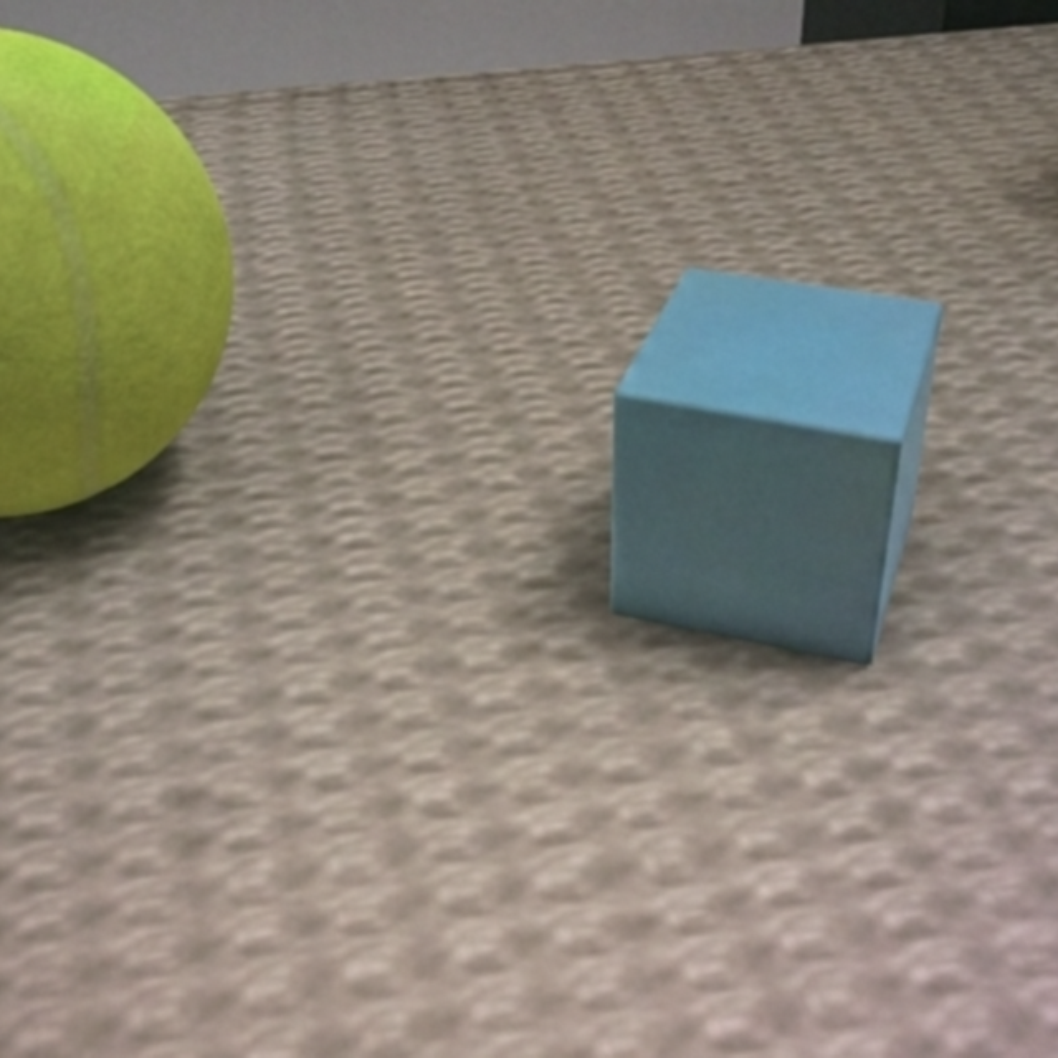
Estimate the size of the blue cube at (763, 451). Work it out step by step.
True span: about 4.8 cm
Edges: (736, 639), (788, 282)
Span in the image = sqrt((788 - 736)^2 + (639 - 282)^2) = 361 px
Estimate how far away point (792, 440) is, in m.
0.196
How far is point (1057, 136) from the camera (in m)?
0.347
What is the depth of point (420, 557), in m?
0.233
